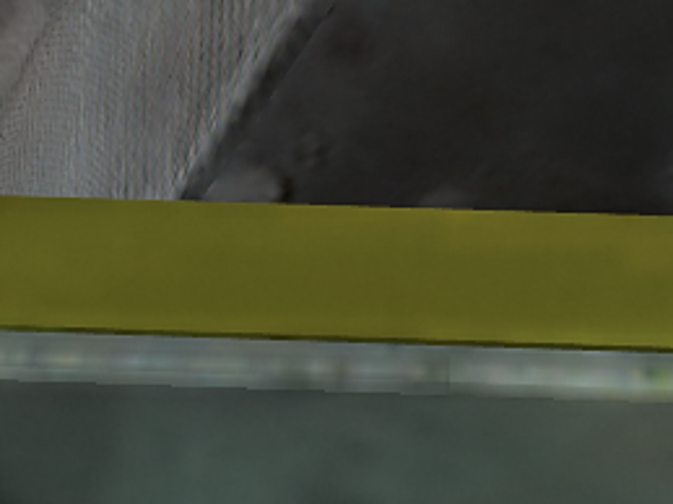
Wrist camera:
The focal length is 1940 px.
> which is nearer, pixel (320, 429) or pixel (650, 128)
Comparing pixel (320, 429) and pixel (650, 128), the smaller distance from the camera belongs to pixel (320, 429).
> which is nearer, pixel (580, 458) or pixel (456, 203)
Comparing pixel (580, 458) and pixel (456, 203), the smaller distance from the camera belongs to pixel (580, 458).
> which is nearer, pixel (284, 164) or pixel (131, 113)
Comparing pixel (284, 164) and pixel (131, 113), the smaller distance from the camera belongs to pixel (284, 164).
> What's the spatial distance between pixel (580, 458) and pixel (131, 113)?
The actual distance between pixel (580, 458) and pixel (131, 113) is close to 235 millimeters.
